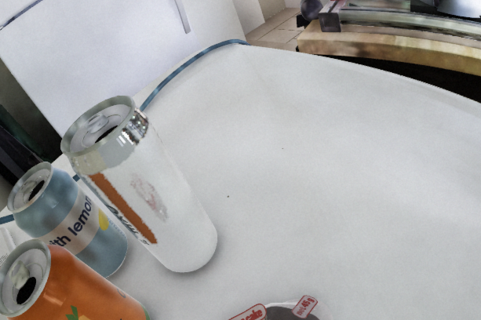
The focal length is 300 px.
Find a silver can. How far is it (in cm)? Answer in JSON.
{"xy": [139, 187], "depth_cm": 17.6}
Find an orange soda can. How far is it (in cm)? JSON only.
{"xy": [73, 315], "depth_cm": 15.3}
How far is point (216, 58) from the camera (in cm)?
53.3
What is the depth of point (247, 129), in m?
0.357
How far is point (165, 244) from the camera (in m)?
0.216
